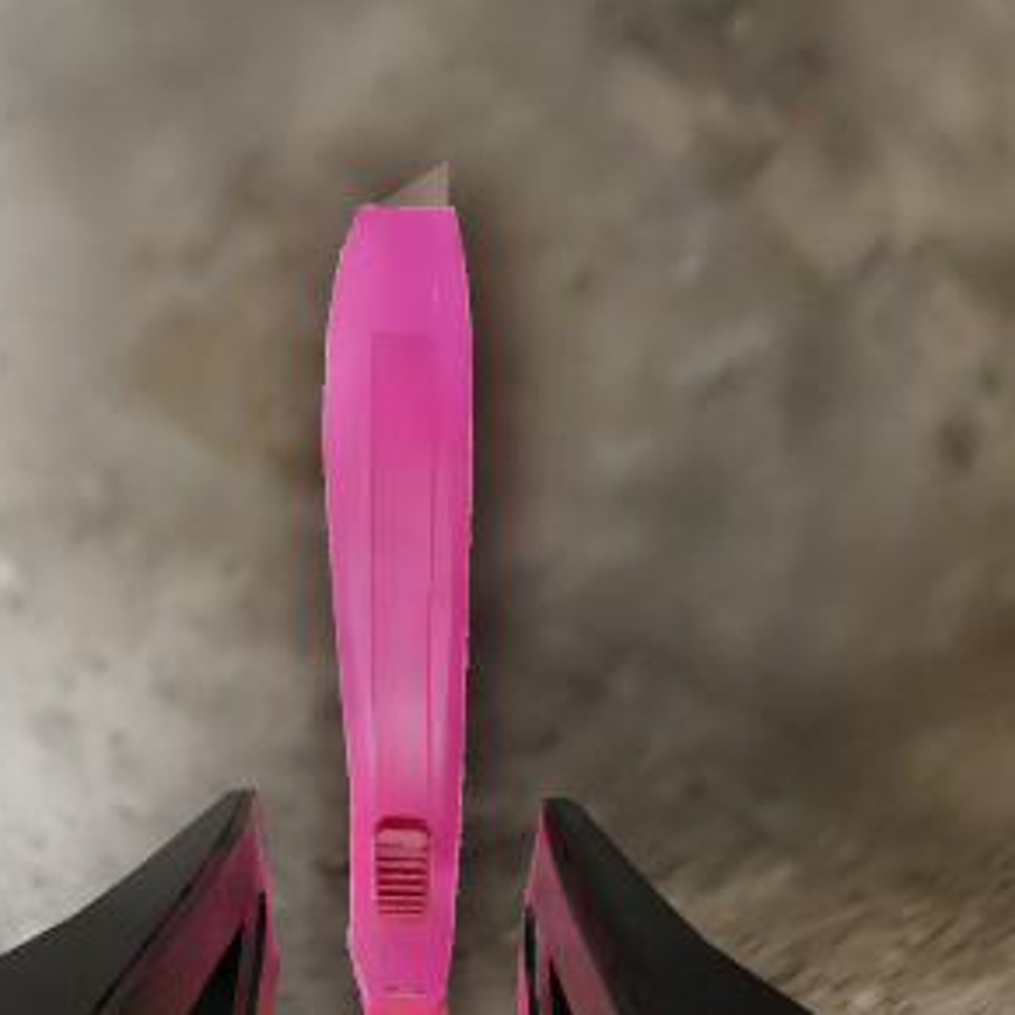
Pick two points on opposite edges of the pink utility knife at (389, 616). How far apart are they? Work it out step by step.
Real size ≈ 1.5 cm
Edge pixels: (336, 616), (468, 616)
Apparent size = 468 - 336 = 132 px
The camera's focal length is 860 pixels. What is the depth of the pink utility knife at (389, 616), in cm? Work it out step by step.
Depth = focal length · real size / apparent size = 860 · 1.5 / 132 = 9.8 cm
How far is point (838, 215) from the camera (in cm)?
8.3
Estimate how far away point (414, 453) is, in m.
0.087
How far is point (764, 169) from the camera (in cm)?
8.2
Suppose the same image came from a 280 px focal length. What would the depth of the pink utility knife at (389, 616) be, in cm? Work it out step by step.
Depth = focal length · real size / apparent size = 280 · 1.5 / 132 = 3.2 cm
